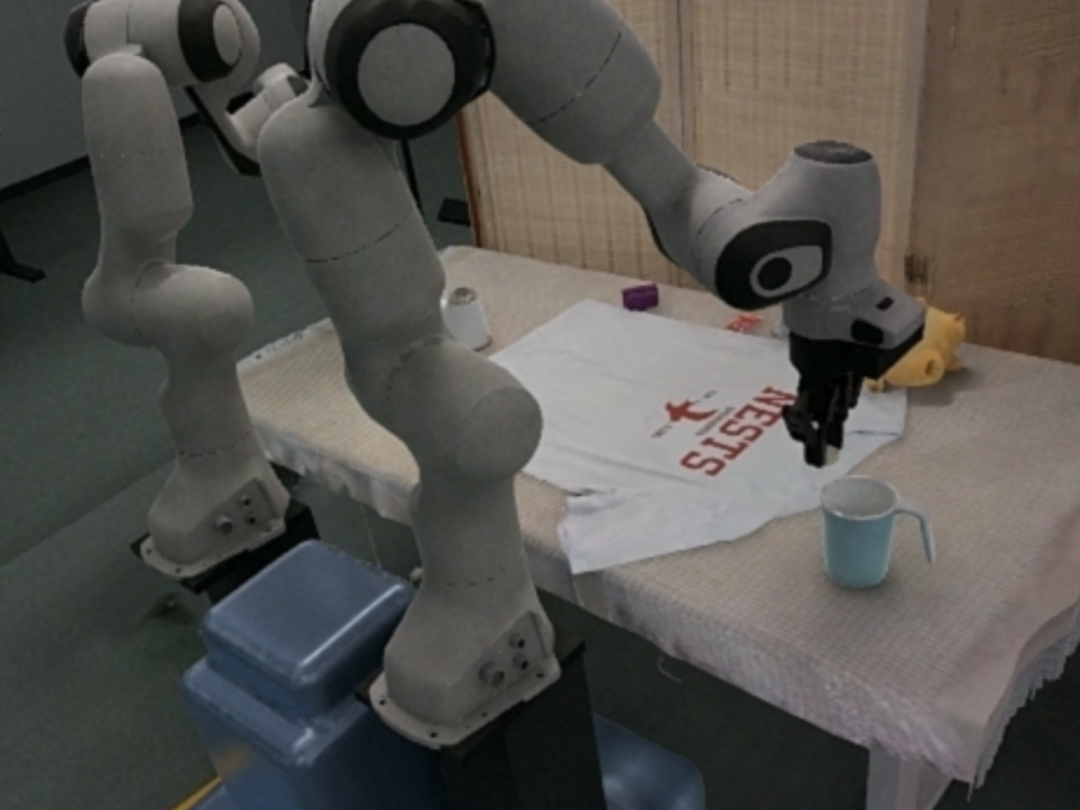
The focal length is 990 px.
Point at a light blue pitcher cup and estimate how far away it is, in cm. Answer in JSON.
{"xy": [849, 506], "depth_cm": 113.6}
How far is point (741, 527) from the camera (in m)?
1.24
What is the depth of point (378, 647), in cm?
120.0
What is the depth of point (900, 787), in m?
1.55
